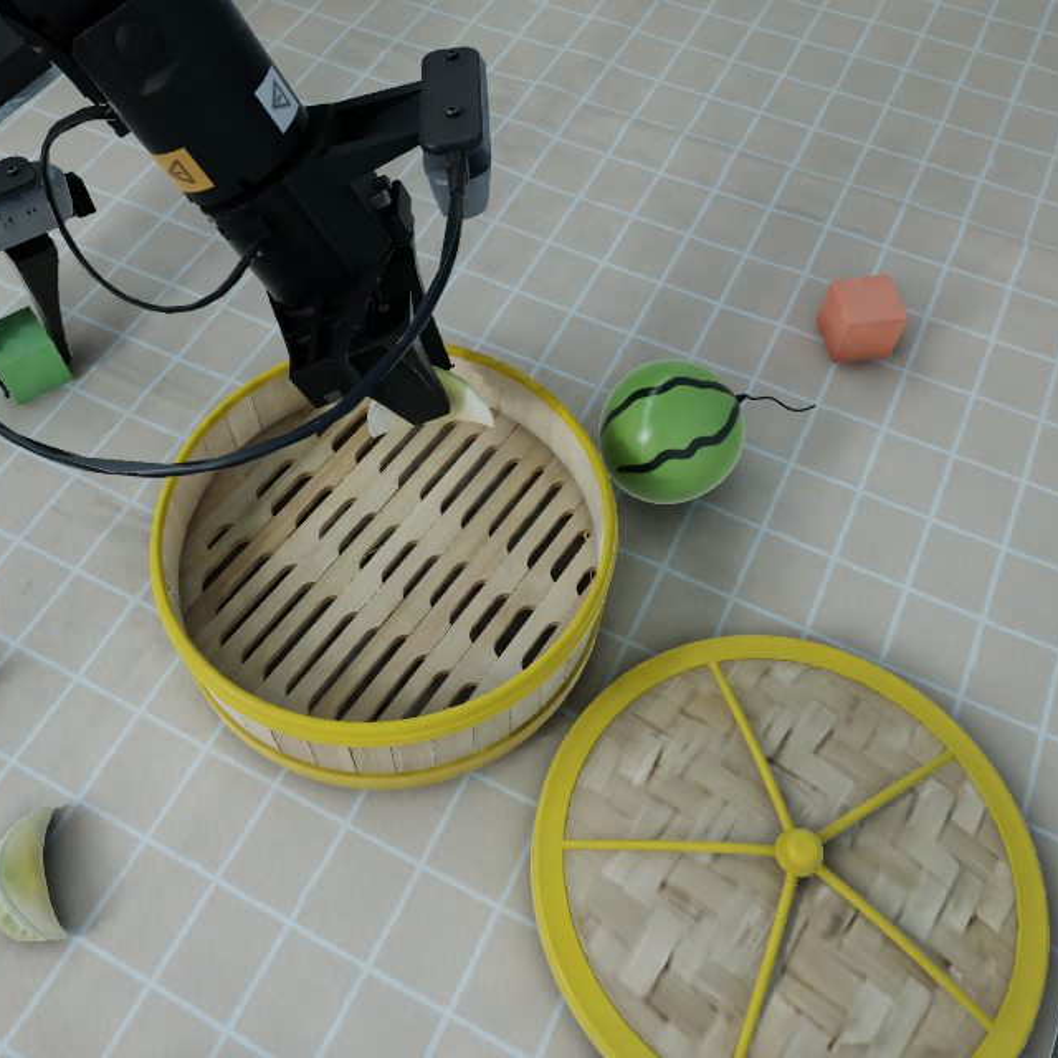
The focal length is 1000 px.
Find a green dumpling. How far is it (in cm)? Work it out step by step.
Location: (19, 873)
Edge pixels: (15, 823), (29, 940)
Span in pixels = sqrt((29 - 15)^2 + (940 - 823)^2) = 118 px
Actual span ≈ 4.9 cm
Depth = focal length * actual span / span in pixels = 1000 * 4.9 / 118 = 41.5 cm
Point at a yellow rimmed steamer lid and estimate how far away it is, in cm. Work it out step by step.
Location: (867, 931)
Edge pixels: (531, 846), (1034, 846)
Span in pixels = 1034 - 531 = 503 px
Actual span ≈ 21.9 cm
Depth = focal length * actual span / span in pixels = 1000 * 21.9 / 503 = 43.5 cm
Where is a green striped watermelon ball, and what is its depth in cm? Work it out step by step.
Location: (683, 404)
Edge pixels: (649, 362), (733, 466)
Span in pixels = sqrt((733 - 649)^2 + (466 - 362)^2) = 134 px
Actual span ≈ 6.8 cm
Depth = focal length * actual span / span in pixels = 1000 * 6.8 / 134 = 50.7 cm
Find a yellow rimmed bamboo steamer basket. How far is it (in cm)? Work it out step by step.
Location: (372, 751)
Edge pixels: (196, 684), (611, 484)
Span in pixels = sqrt((611 - 196)^2 + (684 - 484)^2) = 461 px
Actual span ≈ 21.3 cm
Depth = focal length * actual span / span in pixels = 1000 * 21.3 / 461 = 46.2 cm
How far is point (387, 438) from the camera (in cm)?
53.7
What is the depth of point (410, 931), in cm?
43.4
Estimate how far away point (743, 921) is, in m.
0.406
